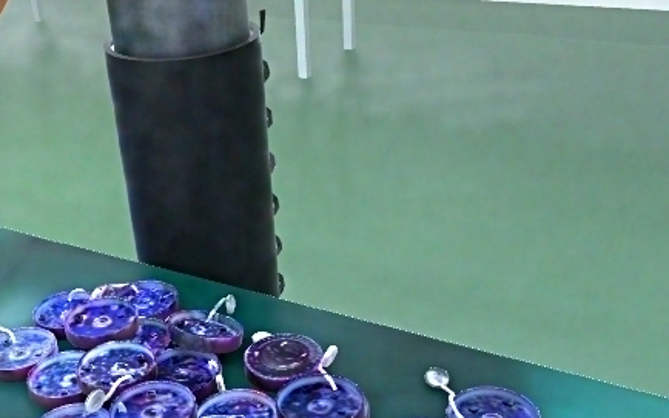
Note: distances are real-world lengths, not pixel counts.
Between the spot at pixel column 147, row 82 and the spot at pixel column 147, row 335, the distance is 9.9 inches.
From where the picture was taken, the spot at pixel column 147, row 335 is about 28.4 inches away.
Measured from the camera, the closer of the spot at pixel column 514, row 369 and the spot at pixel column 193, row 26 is the spot at pixel column 514, row 369.
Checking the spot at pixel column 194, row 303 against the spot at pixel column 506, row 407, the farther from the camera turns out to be the spot at pixel column 194, row 303.
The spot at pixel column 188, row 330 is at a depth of 27.7 inches.
